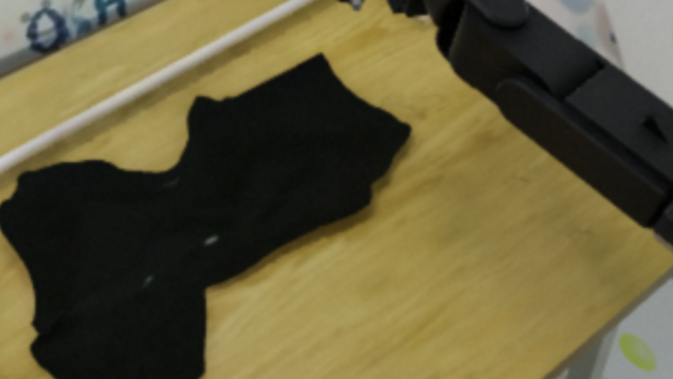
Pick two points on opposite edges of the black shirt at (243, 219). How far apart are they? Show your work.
Real size ≈ 35.8 cm
Endpoints: (35, 311), (396, 153)
Size in the image = √((396 − 35)² + (311 − 153)²) = 394 px
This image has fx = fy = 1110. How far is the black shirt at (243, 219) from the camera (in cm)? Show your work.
Depth = focal length × real size / size in the image = 1110 × 35.8 / 394 = 100.9 cm
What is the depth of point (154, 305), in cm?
93.7
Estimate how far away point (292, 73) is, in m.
1.15
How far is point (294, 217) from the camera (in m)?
1.01
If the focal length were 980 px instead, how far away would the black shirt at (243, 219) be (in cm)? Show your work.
Depth = focal length × real size / size in the image = 980 × 35.8 / 394 = 89.0 cm
